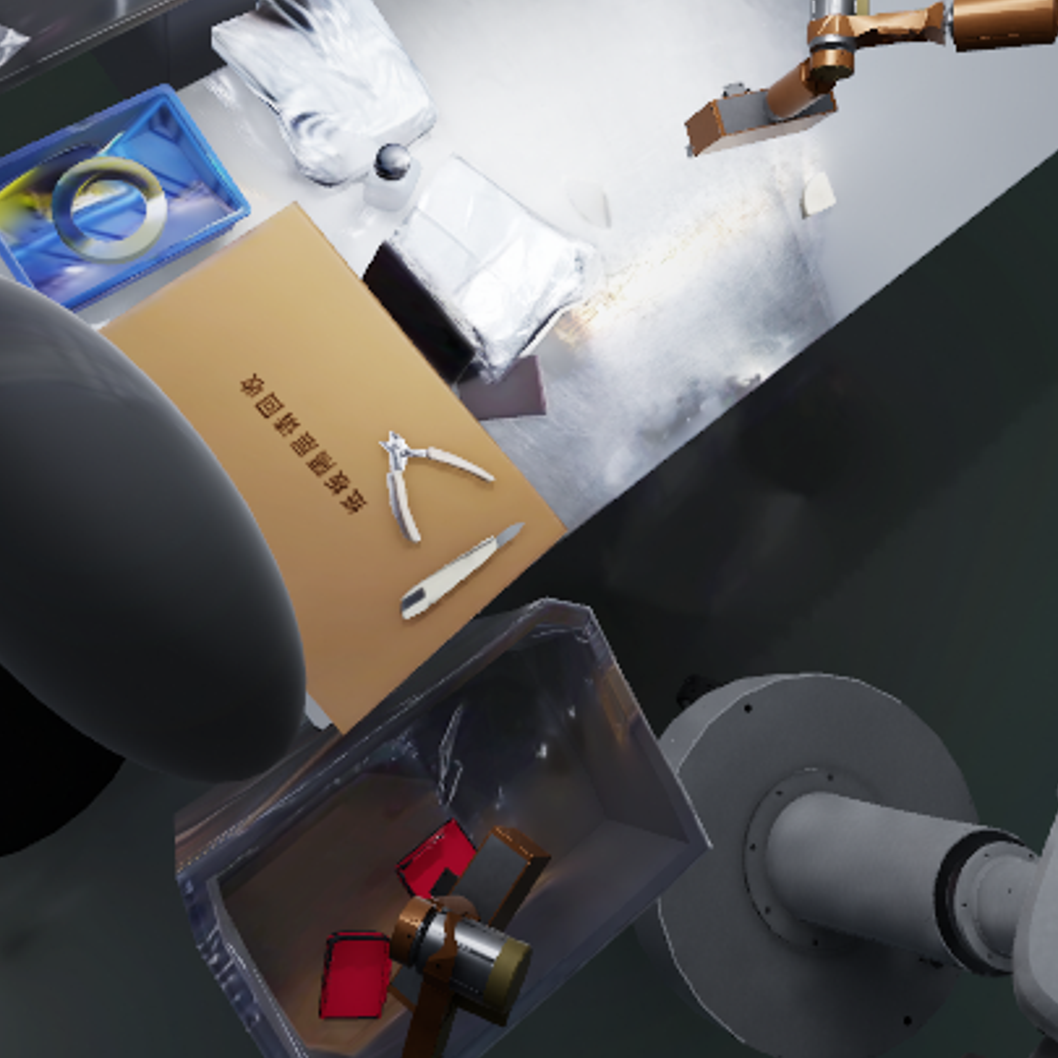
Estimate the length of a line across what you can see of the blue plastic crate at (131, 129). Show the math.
True span ≈ 24.6 cm
Opposite edges: (0, 255), (208, 144)
Apparent span = √((208 − 0)² + (255 − 144)²) = 236 px
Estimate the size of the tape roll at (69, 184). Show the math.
True span ≈ 11.9 cm
Opposite edges: (52, 222), (164, 199)
Apparent span = √((164 − 52)² + (222 − 199)²) = 114 px
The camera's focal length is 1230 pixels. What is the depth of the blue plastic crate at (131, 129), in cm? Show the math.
Distance = focal length × true span / apparent span = 1230 × 24.6 / 236 = 128.2 cm
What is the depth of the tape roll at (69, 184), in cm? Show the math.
Distance = focal length × true span / apparent span = 1230 × 11.9 / 114 = 128.4 cm
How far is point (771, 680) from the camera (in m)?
1.86
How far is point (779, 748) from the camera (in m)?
1.83
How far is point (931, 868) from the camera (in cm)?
142.5
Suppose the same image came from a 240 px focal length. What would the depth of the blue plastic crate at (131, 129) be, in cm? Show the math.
Distance = focal length × true span / apparent span = 240 × 24.6 / 236 = 25.0 cm
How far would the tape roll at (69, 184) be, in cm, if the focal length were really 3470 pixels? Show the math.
Distance = focal length × true span / apparent span = 3470 × 11.9 / 114 = 362.2 cm
